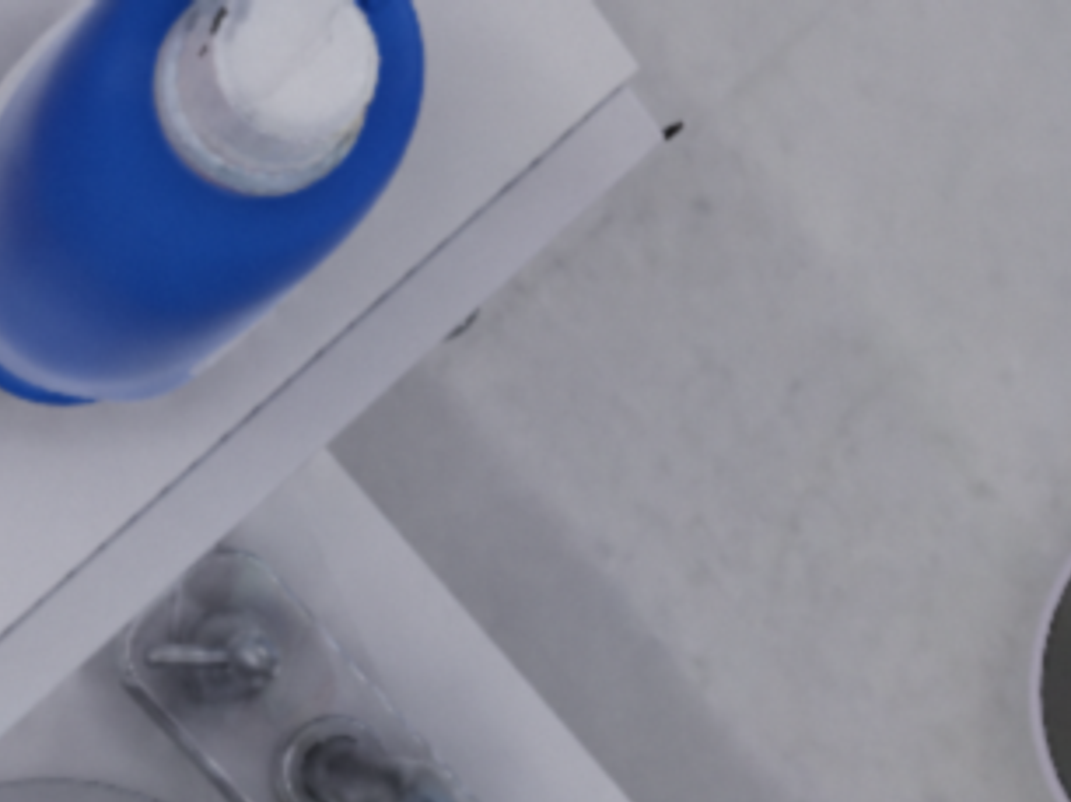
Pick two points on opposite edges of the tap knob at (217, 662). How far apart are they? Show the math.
Physical span ~ 2.8 cm
Opposite edges: (192, 620), (240, 700)
Apparent span = sqrt((240 - 192)**2 + (700 - 620)**2) = 93 px
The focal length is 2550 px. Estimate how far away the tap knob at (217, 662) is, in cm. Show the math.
Depth = focal length * physical span / apparent span = 2550 * 2.8 / 93 = 76.8 cm
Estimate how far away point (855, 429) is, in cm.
135.3
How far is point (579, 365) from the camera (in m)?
1.296
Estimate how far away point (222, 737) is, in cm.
78.2
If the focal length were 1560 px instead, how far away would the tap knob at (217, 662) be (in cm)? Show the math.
Depth = focal length * physical span / apparent span = 1560 * 2.8 / 93 = 47.0 cm
